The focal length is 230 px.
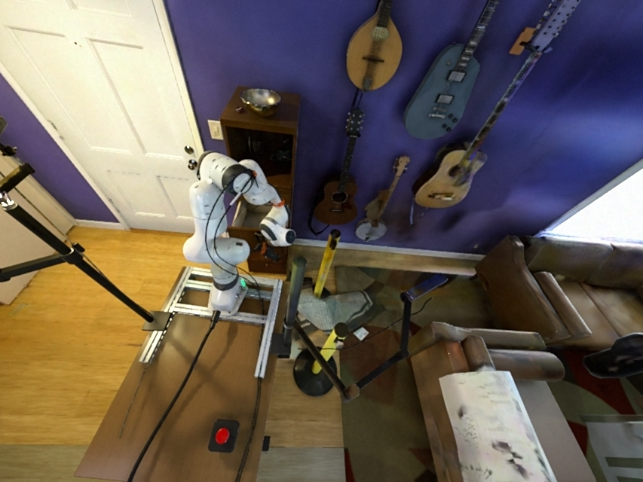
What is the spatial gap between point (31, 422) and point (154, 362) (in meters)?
1.329

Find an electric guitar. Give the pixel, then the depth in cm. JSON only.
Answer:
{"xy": [457, 76], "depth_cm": 118.4}

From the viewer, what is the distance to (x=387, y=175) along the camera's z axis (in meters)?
1.845

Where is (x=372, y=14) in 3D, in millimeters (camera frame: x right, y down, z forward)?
(240, -1087, 1112)

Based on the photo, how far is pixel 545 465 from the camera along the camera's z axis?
1024 millimetres

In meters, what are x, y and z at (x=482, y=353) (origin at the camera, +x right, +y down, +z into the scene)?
(0.865, 0.607, 1.286)

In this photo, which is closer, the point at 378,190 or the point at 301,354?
the point at 301,354

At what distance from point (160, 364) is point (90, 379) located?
3.835 ft

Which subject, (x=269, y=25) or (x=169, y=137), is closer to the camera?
(x=269, y=25)

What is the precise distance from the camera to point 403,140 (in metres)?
1.619

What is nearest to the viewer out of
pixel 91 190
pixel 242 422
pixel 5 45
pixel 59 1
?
pixel 242 422

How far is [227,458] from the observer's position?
0.834 metres

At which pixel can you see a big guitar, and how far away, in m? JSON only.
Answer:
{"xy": [464, 162], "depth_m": 1.535}

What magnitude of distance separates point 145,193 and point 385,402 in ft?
8.584

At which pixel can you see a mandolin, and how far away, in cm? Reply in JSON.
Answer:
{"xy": [365, 71], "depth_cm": 119.2}

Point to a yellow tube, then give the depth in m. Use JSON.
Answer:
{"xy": [332, 237], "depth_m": 1.343}

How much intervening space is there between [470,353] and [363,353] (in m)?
0.834

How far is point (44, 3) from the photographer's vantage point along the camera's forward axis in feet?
3.379

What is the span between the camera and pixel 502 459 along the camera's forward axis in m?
1.042

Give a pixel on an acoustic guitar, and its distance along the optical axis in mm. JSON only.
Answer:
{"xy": [341, 208], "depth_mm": 1883}

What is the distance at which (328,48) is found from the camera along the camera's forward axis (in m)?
1.207

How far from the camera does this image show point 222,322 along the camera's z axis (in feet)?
3.663

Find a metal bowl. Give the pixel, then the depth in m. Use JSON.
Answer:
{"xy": [264, 104], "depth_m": 1.185}
